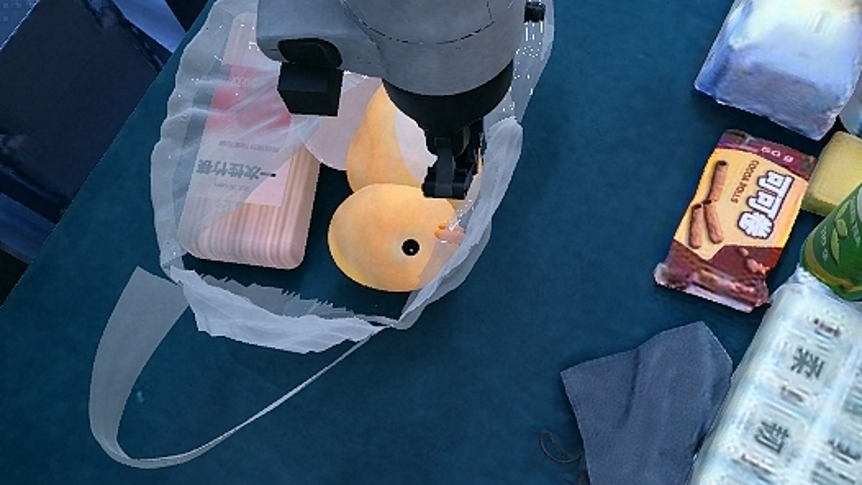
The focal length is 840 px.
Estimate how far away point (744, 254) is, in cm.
70.5
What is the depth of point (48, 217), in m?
0.97
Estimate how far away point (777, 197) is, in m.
0.72
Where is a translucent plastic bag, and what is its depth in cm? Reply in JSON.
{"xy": [240, 113], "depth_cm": 70.0}
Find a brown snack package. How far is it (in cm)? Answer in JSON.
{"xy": [708, 266], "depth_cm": 70.9}
